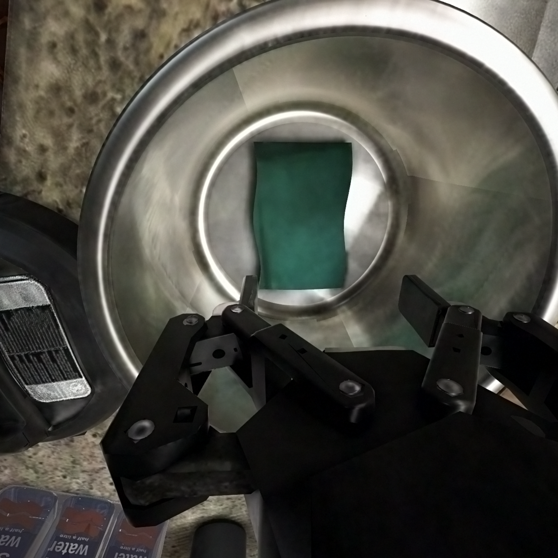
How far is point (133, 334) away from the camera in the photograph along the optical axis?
0.428ft

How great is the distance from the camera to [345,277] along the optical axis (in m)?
0.263

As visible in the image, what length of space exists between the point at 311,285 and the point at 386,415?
0.179 metres

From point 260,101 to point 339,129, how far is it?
63 mm

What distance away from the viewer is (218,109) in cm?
13.7

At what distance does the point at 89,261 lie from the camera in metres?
0.106

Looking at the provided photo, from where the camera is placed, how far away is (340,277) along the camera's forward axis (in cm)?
25.0

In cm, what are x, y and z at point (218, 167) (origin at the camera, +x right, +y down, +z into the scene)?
(-4.5, -8.4, 22.0)

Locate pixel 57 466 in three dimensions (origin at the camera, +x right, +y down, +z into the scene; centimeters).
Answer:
(-25.6, 21.7, 34.1)

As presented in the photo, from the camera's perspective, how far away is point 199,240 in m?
0.239

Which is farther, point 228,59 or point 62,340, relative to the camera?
point 62,340

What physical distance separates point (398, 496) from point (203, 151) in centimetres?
21.5

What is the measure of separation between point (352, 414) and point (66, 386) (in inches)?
9.99

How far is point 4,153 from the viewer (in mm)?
209

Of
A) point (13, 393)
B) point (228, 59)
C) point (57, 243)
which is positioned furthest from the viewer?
point (13, 393)

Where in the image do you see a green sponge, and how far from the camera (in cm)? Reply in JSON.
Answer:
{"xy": [297, 246], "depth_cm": 23.7}

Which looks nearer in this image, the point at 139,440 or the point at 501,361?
the point at 139,440

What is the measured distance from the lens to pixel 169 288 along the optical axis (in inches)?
7.06
